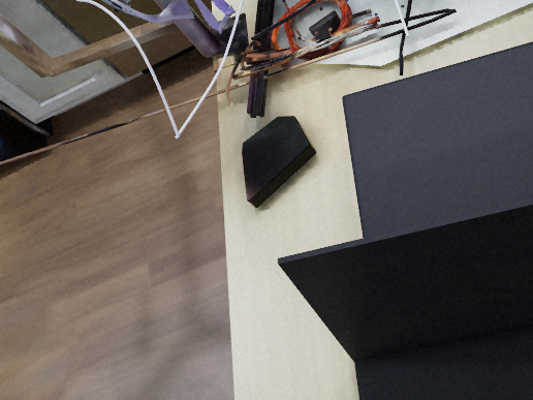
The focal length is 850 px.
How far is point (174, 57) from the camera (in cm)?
232.2
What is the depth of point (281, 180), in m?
1.176
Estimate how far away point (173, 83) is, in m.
2.300
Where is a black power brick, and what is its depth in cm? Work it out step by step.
Location: (270, 149)
Edges: (244, 180), (302, 127)
Size in the image = √((302 − 244)² + (180 − 127)²) = 79 px
True size ≈ 10.9 cm
Depth = focal length × true size / size in the image = 850 × 10.9 / 79 = 117.3 cm
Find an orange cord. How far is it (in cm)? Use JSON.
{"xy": [346, 27], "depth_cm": 123.6}
